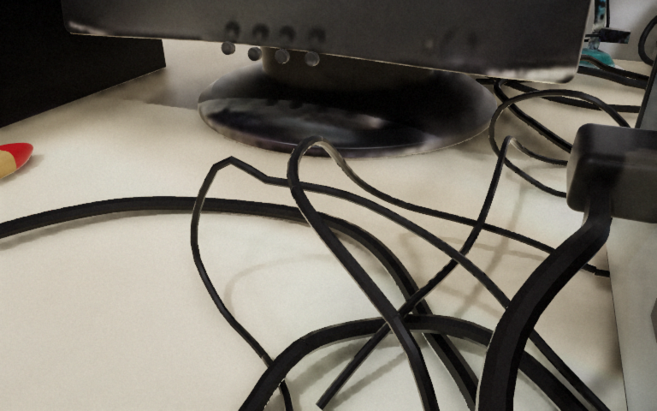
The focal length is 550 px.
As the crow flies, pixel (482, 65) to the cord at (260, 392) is 8.5 inches.
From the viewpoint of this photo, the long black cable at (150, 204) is 11.7 inches away.
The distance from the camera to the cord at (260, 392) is 7.0 inches.
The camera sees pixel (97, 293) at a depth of 9.5 inches.
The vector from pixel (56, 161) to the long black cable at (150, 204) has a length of 4.4 inches.
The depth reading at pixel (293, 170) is 6.0 inches.
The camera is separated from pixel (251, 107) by 16.0 inches.
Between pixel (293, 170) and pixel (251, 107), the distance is 10.4 inches.
